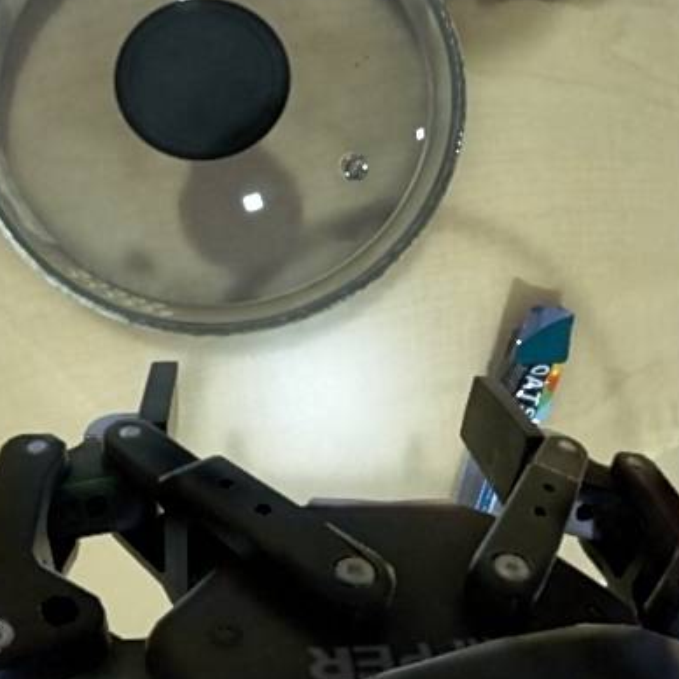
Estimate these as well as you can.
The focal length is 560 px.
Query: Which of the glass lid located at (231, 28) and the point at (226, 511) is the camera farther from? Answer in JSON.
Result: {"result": "glass lid located at (231, 28)"}
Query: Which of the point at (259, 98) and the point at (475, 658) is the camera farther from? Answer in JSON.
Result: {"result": "point at (259, 98)"}
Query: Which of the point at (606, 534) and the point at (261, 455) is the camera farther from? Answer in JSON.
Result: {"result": "point at (261, 455)"}
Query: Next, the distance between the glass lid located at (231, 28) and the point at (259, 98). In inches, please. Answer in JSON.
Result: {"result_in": 1}
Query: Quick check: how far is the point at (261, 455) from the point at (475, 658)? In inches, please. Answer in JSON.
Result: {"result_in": 10}
